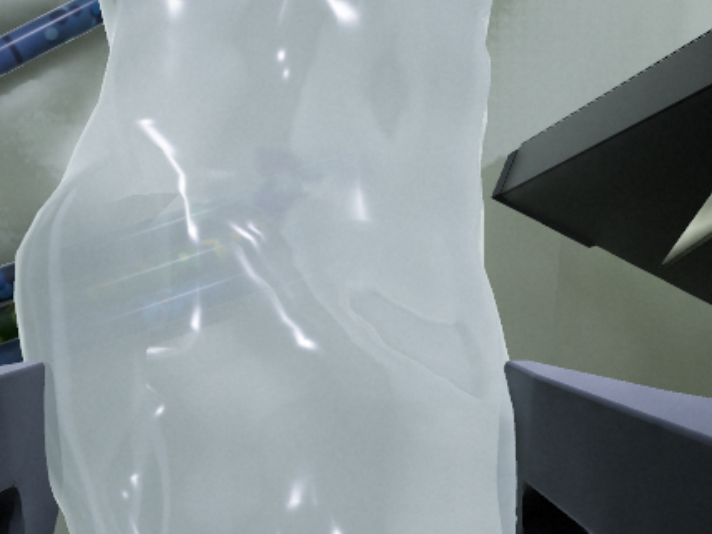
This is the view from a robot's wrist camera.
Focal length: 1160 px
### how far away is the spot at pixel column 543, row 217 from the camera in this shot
about 297 millimeters

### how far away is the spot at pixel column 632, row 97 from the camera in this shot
about 239 millimeters

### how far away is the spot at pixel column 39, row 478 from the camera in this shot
about 107 millimeters

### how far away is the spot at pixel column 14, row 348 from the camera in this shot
about 256 millimeters

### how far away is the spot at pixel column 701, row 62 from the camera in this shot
about 214 millimeters

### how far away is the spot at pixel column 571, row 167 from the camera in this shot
about 261 millimeters

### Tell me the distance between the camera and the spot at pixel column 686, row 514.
about 61 millimeters

